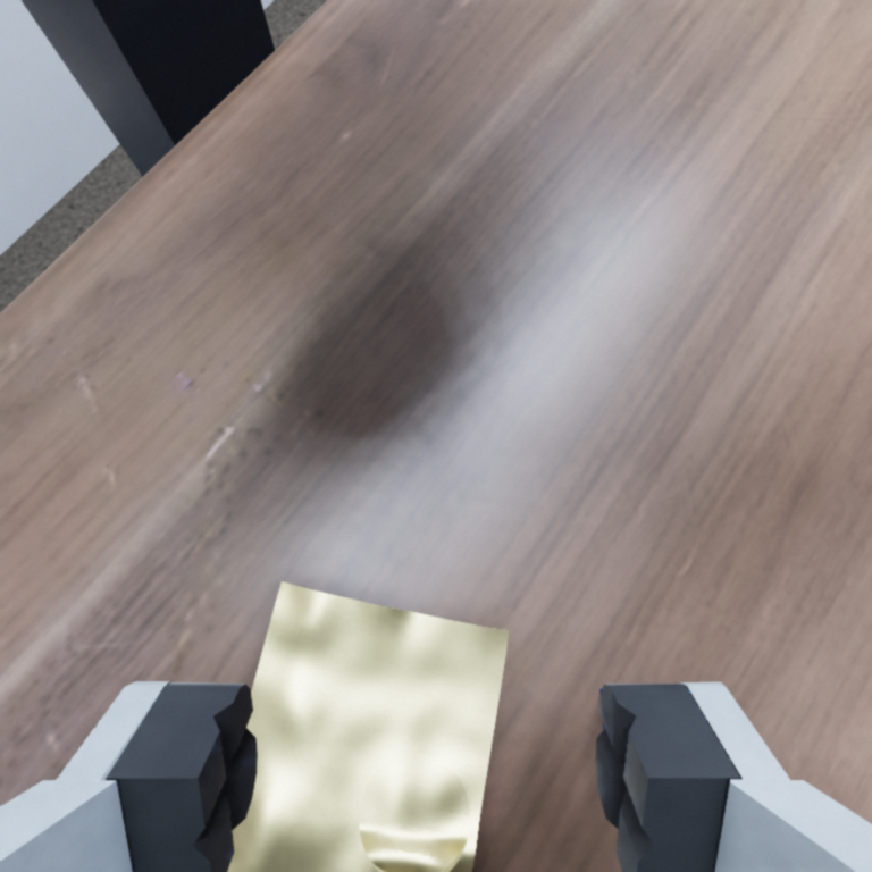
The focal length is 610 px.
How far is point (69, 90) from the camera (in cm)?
112.5
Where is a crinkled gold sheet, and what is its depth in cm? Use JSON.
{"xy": [392, 808], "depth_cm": 19.3}
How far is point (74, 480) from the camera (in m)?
0.224
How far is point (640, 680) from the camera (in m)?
0.208
